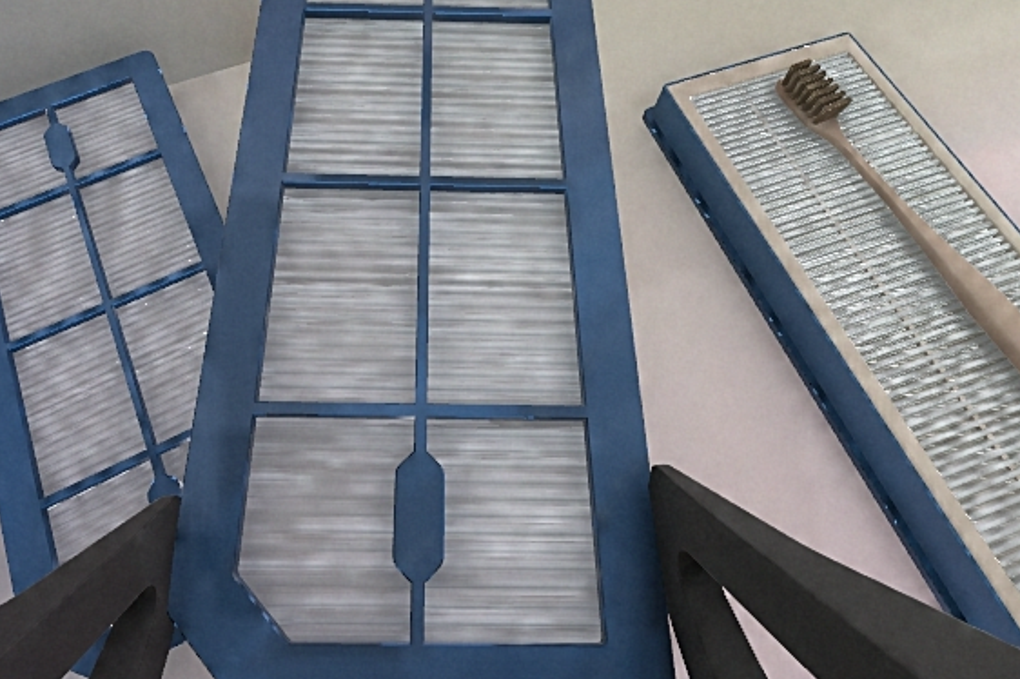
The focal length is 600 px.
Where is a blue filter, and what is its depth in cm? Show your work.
Location: (443, 469)
Edge pixels: (212, 300), (629, 300)
Apparent span = 629 - 212 = 417 px
True span ≈ 8.6 cm
Distance = focal length · true span / apparent span = 600 · 8.6 / 417 = 12.4 cm
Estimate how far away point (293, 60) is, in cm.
14.8
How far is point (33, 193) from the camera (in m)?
0.216
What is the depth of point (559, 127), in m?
0.144
